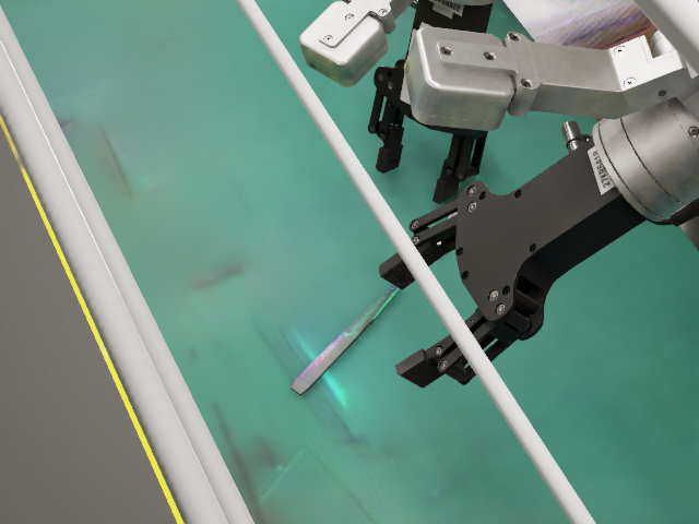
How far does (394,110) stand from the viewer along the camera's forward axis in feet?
3.699

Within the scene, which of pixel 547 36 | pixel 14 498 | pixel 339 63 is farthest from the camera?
pixel 547 36

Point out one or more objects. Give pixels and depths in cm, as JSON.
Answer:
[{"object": "long thin flat bar", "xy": [366, 319], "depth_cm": 109.4}]

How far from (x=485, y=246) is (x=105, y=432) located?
345mm

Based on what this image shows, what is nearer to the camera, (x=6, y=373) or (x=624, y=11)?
(x=6, y=373)

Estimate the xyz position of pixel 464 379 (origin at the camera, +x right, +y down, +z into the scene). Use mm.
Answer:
(58, 59, 802)

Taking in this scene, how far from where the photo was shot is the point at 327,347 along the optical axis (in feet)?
3.553

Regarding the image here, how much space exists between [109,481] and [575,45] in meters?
1.432

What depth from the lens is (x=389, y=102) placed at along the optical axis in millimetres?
1122

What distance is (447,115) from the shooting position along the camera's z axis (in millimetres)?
704

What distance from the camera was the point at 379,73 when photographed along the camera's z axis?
111.6cm

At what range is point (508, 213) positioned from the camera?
31.65 inches

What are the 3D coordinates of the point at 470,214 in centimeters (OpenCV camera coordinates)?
(6.3, -2.5, 82.4)

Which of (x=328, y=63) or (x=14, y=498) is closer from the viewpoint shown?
(x=14, y=498)

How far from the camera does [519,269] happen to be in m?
0.782

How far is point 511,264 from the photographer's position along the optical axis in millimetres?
786

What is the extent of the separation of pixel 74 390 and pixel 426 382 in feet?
1.105

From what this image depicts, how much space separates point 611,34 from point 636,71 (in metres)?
1.169
